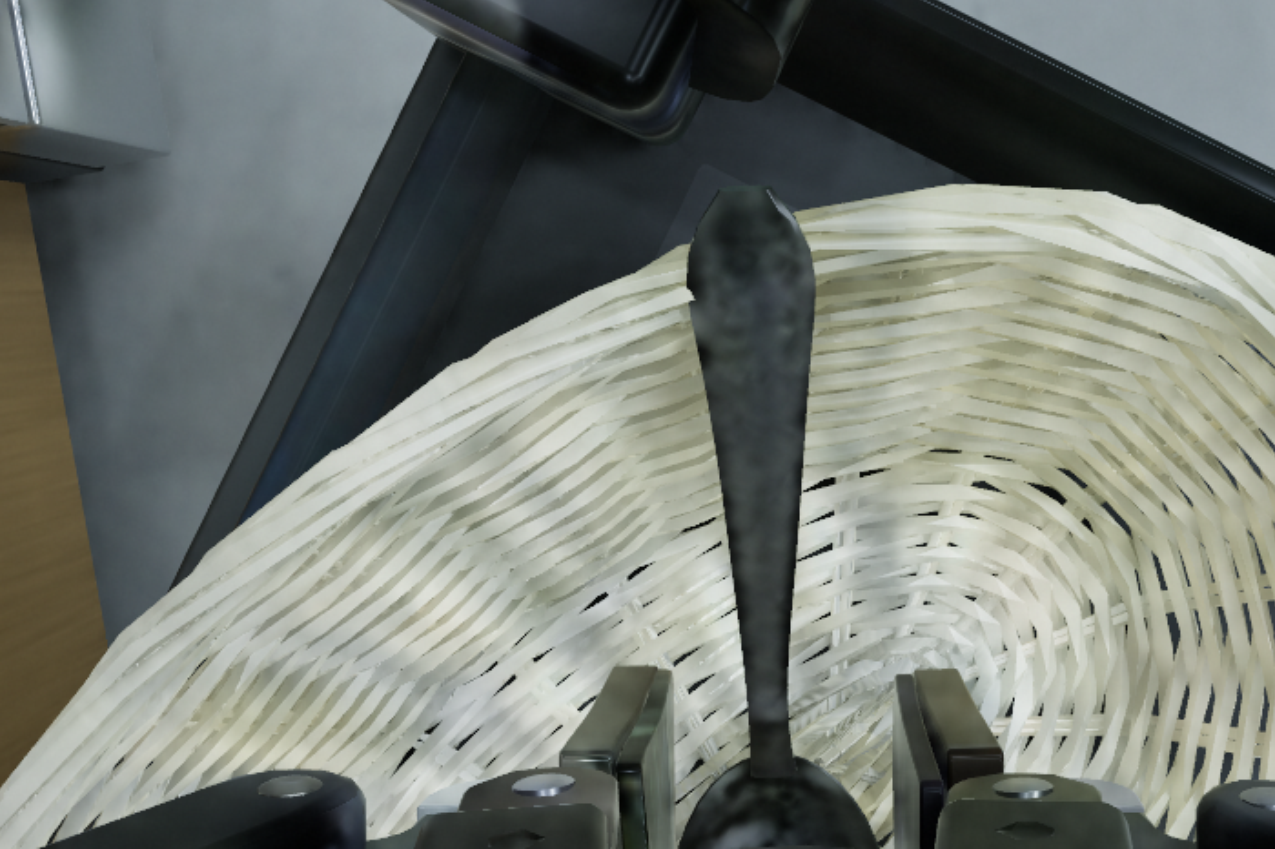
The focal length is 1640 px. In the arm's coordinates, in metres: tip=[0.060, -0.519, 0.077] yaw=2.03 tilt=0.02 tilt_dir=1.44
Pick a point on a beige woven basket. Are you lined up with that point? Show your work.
Beige woven basket: pixel (891, 336)
Spot straight below the gripper: (784, 658)
Offset right in the picture ~ 0.015 m
Offset up in the picture ~ 0.045 m
Picture right, in the arm's axes = (cos(yaw), sin(yaw)) = (cos(2.03), sin(2.03)) = (-0.443, 0.896)
Picture up, in the arm's axes = (-sin(yaw), cos(yaw)) = (-0.896, -0.443)
Move = offset right * picture right + offset up * picture up = 0.015 * (-0.443, 0.896) + 0.045 * (-0.896, -0.443) = (-0.047, -0.006) m
Target = tip + move = (0.060, -0.519) + (-0.047, -0.006) = (0.013, -0.525) m
Distance to move = sqrt((-0.047)**2 + (-0.006)**2) = 0.047 m
Lined up (within 0.02 m)? 0.047 >= 0.02, so no
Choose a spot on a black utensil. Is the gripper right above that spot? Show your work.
Black utensil: pixel (725, 277)
Spot straight below the gripper: (784, 658)
Offset right in the picture ~ -0.007 m
Offset up in the picture ~ 0.053 m
Picture right, in the arm's axes = (cos(yaw), sin(yaw)) = (cos(2.03), sin(2.03)) = (-0.443, 0.896)
Picture up, in the arm's axes = (-sin(yaw), cos(yaw)) = (-0.896, -0.443)
Move = offset right * picture right + offset up * picture up = -0.007 * (-0.443, 0.896) + 0.053 * (-0.896, -0.443) = (-0.044, -0.030) m
Target = tip + move = (0.060, -0.519) + (-0.044, -0.030) = (0.016, -0.549) m
Distance to move = sqrt((-0.044)**2 + (-0.030)**2) = 0.053 m
Lined up (within 0.02 m)? 0.053 >= 0.02, so no
